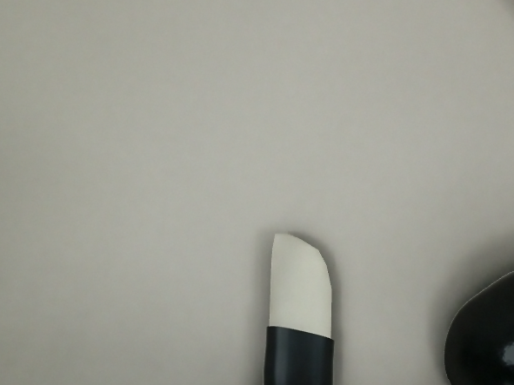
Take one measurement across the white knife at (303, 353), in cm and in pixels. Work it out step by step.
Real size ≈ 2.2 cm
Endpoints: (264, 352), (333, 354)
Apparent size = √((333 − 264)² + (354 − 352)²) = 69 px
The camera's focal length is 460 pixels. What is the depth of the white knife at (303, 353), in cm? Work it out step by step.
Depth = focal length × real size / apparent size = 460 × 2.2 / 69 = 14.7 cm
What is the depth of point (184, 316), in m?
0.16
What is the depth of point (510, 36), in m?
0.18
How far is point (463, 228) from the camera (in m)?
0.17
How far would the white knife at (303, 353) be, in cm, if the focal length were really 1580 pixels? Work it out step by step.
Depth = focal length × real size / apparent size = 1580 × 2.2 / 69 = 50.4 cm
